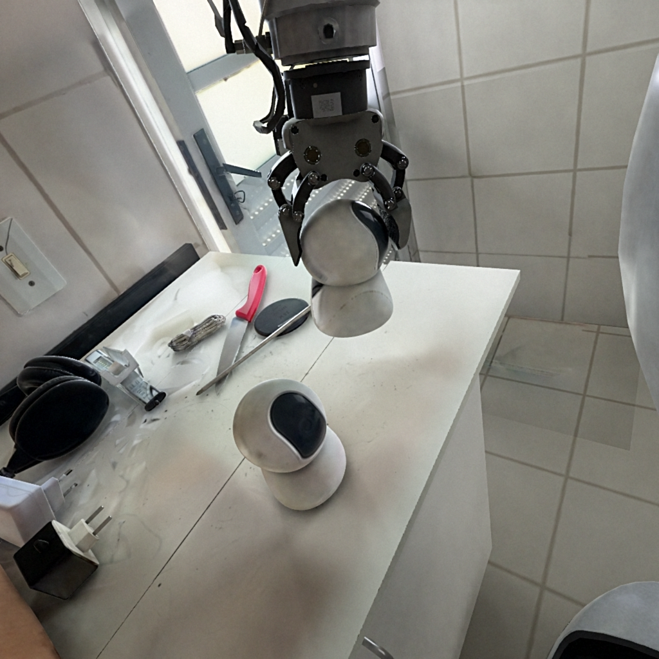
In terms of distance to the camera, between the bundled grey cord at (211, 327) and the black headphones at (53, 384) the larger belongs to the bundled grey cord.
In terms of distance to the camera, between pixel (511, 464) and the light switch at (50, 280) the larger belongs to pixel (511, 464).
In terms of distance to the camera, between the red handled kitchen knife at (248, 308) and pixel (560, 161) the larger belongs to pixel (560, 161).
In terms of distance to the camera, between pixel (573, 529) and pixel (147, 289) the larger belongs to pixel (573, 529).
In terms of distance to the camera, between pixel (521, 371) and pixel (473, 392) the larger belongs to pixel (521, 371).
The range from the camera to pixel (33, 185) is 632 millimeters.
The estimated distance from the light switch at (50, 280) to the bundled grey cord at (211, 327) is 284 millimeters.
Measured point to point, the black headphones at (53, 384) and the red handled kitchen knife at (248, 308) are 271 millimeters apart.
